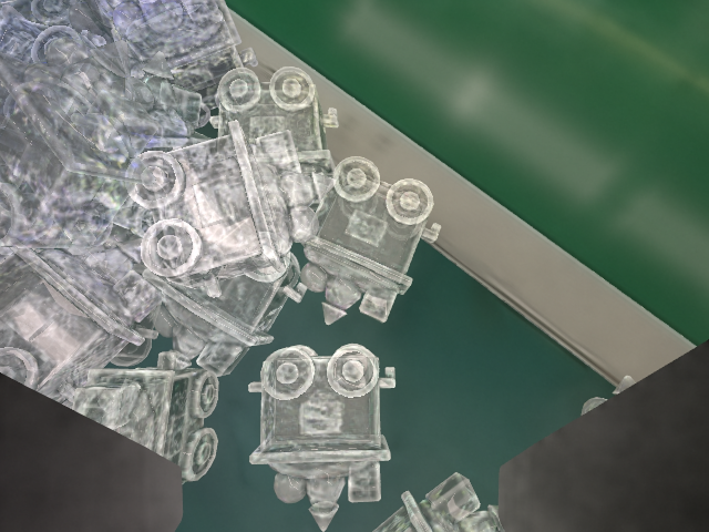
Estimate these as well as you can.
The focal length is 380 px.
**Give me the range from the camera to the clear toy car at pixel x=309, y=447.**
Approx. 0.155 m

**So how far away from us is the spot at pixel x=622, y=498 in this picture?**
Approx. 0.046 m

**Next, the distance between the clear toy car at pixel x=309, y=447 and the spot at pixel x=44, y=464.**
Approx. 0.120 m

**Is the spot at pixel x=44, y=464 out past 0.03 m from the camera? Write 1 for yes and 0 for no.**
1

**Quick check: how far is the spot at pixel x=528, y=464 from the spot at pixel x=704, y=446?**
Approx. 0.037 m

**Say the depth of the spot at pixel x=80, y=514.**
Approx. 0.052 m

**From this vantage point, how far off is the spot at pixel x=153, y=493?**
Approx. 0.070 m

